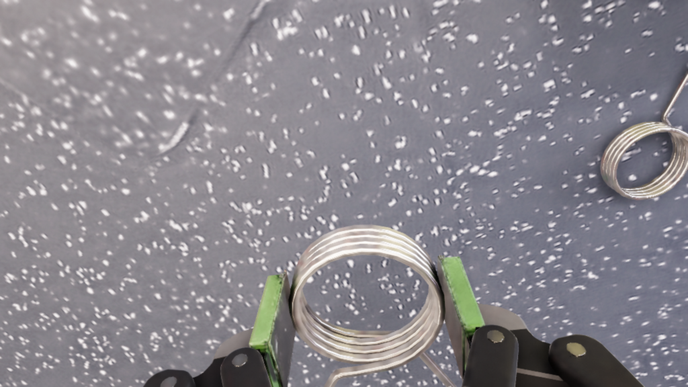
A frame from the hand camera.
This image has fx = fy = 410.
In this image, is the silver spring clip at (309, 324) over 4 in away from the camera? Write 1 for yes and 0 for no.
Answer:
1
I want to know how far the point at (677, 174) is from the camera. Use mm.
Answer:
308 mm.
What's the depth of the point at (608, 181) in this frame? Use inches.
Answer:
Estimated at 12.4 in.
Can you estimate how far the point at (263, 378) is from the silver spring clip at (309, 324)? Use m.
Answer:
Around 0.054 m, point to point.
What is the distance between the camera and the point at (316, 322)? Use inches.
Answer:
Roughly 6.8 in from the viewpoint.
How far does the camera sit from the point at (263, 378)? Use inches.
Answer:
4.3 in from the camera.
